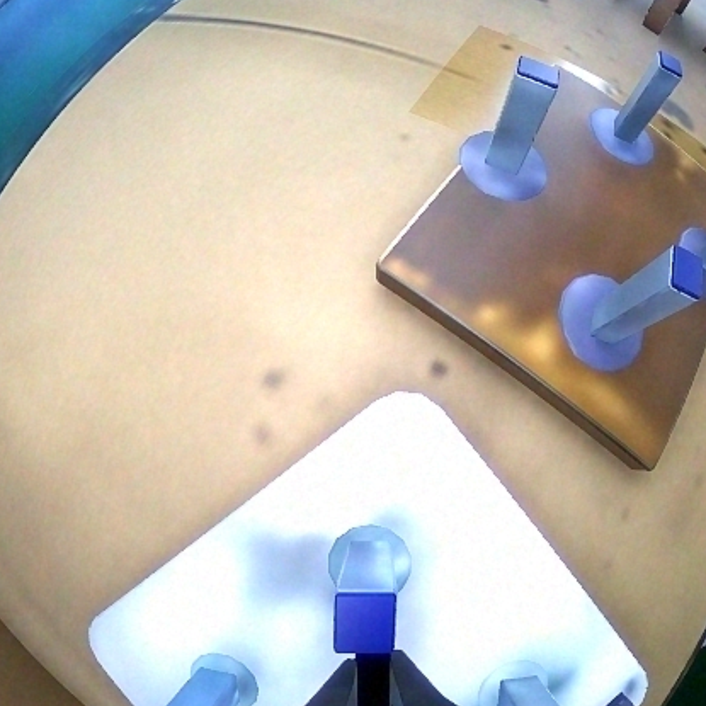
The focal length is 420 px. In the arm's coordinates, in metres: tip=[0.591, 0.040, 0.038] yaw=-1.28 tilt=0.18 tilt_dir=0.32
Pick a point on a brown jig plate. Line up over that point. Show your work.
Brown jig plate: pixel (524, 223)
Going straight down, the gripper lands at: (374, 651)
Offset right in the picture ≈ 0.049 m
Offset up in the picture ≈ 0.130 m
Picture right, in the arm's axes = (cos(yaw), sin(yaw)) = (cos(-1.28), sin(-1.28)) = (0.287, -0.958)
Picture up, in the arm's axes = (-sin(yaw), cos(yaw)) = (0.958, 0.287)
Move = offset right × picture right + offset up × picture up = 0.049 × (0.287, -0.958) + 0.130 × (0.958, 0.287) = (0.139, -0.010) m
Target = tip + move = (0.591, 0.040) + (0.139, -0.010) = (0.730, 0.030) m
Distance to move = √(0.139² + (-0.010)²) = 0.139 m
Lined up to begin with (within 0.02 m)? 0.139 ≥ 0.02, so no
